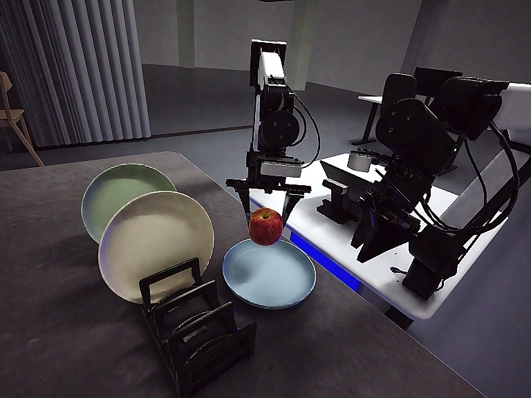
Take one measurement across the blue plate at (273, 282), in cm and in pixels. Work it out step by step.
Real span ≈ 19.3 cm
Opposite edges: (222, 273), (315, 275)
Span in the image = √((315 − 222)² + (275 − 273)²) = 93 px
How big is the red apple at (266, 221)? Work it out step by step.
Real span ≈ 7.4 cm
Opposite edges: (261, 245), (269, 208)
Span in the image = √((269 − 261)² + (245 − 208)²) = 38 px
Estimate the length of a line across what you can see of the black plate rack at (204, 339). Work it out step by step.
Real span ≈ 18.5 cm
Opposite edges: (176, 264), (223, 374)
Span in the image = √((223 − 176)² + (374 − 264)²) = 120 px
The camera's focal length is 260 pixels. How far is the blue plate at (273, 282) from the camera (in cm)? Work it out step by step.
Depth = focal length × real span / span in the image = 260 × 19.3 / 93 = 54.0 cm
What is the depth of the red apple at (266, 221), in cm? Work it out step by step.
Depth = focal length × real span / span in the image = 260 × 7.4 / 38 = 50.6 cm
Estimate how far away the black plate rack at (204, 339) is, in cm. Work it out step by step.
Depth = focal length × real span / span in the image = 260 × 18.5 / 120 = 40.1 cm
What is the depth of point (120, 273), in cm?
44.1
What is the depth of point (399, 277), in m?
0.606
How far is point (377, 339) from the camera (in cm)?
46.2
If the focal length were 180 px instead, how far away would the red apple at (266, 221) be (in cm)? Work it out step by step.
Depth = focal length × real span / span in the image = 180 × 7.4 / 38 = 35.1 cm
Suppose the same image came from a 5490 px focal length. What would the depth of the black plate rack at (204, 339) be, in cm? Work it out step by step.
Depth = focal length × real span / span in the image = 5490 × 18.5 / 120 = 846.4 cm
